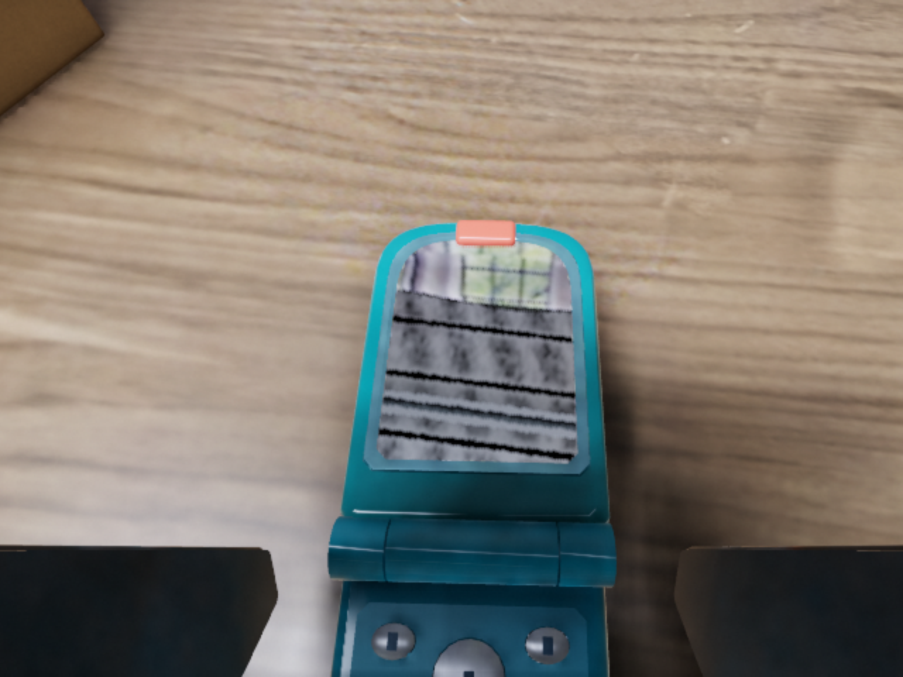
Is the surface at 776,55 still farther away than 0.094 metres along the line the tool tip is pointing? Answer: Yes.
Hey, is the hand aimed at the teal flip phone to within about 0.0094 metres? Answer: No.
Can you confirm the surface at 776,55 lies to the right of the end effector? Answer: Yes.
